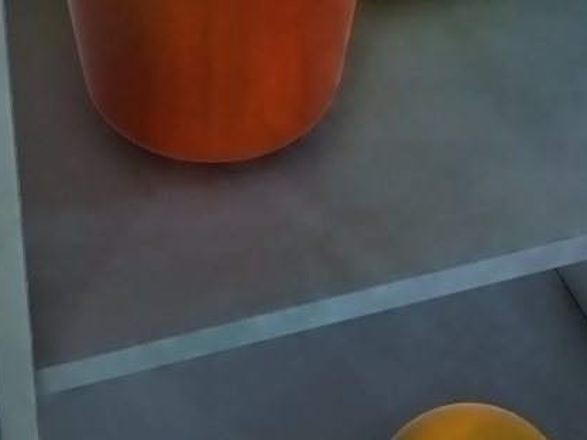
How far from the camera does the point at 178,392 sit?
802 millimetres

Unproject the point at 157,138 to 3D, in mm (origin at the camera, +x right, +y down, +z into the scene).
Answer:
(-30, -18, 519)

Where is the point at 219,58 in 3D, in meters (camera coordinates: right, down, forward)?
(-0.016, -0.035, 0.495)

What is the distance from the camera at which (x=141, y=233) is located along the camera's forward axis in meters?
0.513

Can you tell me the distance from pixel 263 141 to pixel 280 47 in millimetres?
30

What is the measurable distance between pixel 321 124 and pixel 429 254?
48 mm

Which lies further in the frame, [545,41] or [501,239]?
[545,41]

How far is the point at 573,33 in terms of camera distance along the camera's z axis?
0.566m

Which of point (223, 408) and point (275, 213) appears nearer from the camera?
point (275, 213)

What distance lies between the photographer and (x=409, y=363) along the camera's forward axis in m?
0.814

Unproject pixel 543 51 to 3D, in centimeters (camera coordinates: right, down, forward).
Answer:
(6.1, -4.1, 56.1)

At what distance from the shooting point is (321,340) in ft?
2.694

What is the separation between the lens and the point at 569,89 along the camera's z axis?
551 millimetres

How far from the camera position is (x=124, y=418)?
0.793 metres

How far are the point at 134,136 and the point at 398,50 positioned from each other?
0.075 metres

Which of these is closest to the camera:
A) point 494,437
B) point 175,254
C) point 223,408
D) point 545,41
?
point 175,254

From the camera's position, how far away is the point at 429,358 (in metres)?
0.816

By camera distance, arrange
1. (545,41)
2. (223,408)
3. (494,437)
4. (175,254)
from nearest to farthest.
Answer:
(175,254), (545,41), (494,437), (223,408)

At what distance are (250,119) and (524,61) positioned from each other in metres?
0.081

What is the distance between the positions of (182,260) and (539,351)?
33.3cm

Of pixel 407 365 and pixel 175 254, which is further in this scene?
pixel 407 365

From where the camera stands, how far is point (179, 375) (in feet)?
2.650

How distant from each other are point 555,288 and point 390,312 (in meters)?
0.062
